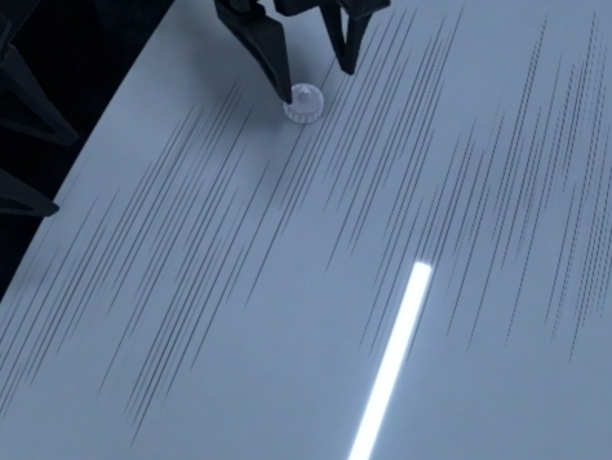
How much distance lies between pixel column 599, row 142 and pixel column 439, row 389, point to point?
Options: 497 mm | 255 mm
255 mm
How much distance lies between pixel column 17, row 102 and pixel column 460, row 168, point to point?
Options: 75 mm | 633 mm | 153 mm | 311 mm
633 mm
How much distance lies between pixel column 561, row 328 and pixel column 9, row 365, point to point?
Options: 392 mm | 243 mm
392 mm
Which of pixel column 9, row 365 or pixel column 460, row 168 is the shorter distance from the camera?
Options: pixel column 460, row 168 | pixel column 9, row 365
pixel column 9, row 365
What depth does the camera see pixel column 411, row 365 at?
Options: 142 mm | 251 mm | 443 mm | 782 mm
443 mm
How far from the camera would you say pixel column 599, row 142 is?
Options: 171 mm | 910 mm | 521 mm | 298 mm
521 mm
From where the camera stands, is pixel column 17, row 102 or pixel column 561, row 328 closer?
Options: pixel column 561, row 328 | pixel column 17, row 102
pixel column 561, row 328
What depth would a depth sensor at the camera report for pixel column 439, row 389?
Options: 1603 mm | 437 mm | 837 mm | 3069 mm
437 mm
